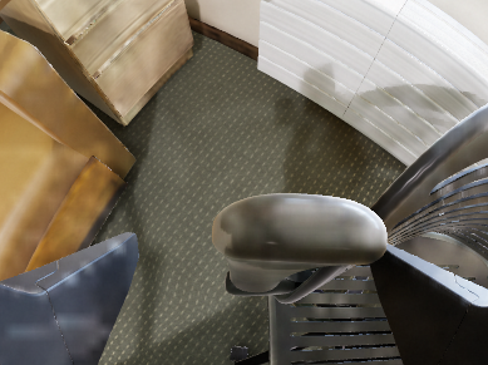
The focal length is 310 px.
[request] The black office chair at <478, 213> on the left side of the tool? Return a boolean.
[reply] false
[request] Is the spot at pixel <398, 217> to the gripper's left or to its right?
[reply] right
[request] how much further forward from the fingertips to the black office chair at <478, 213>
Use centimeters. No need to be exact. Leave out the unit.
[reply] 15
[request] How far is the spot at pixel <398, 217> beyond where the jaws currently end, along the gripper axis (centimeters)? No need to be exact. Leave out the unit.
[reply] 6
